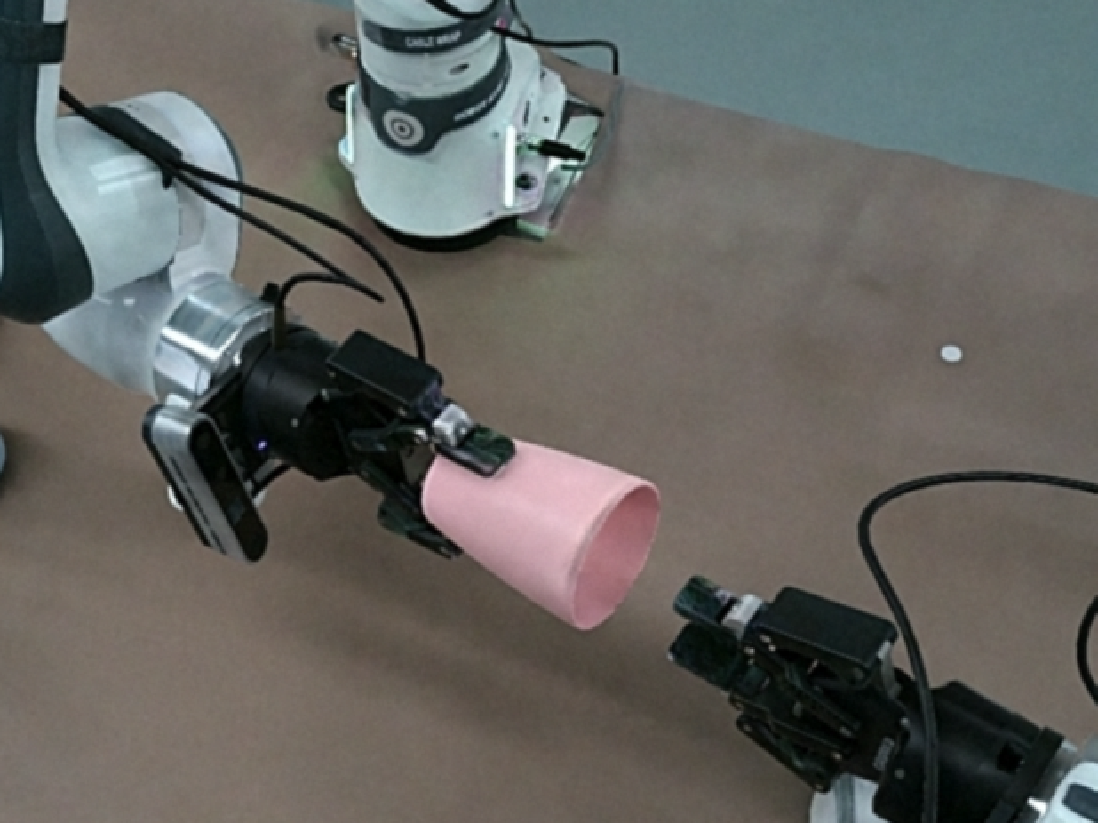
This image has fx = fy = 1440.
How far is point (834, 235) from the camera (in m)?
1.23
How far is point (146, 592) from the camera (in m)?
1.10
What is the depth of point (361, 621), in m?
1.07
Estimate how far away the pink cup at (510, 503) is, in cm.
75.4
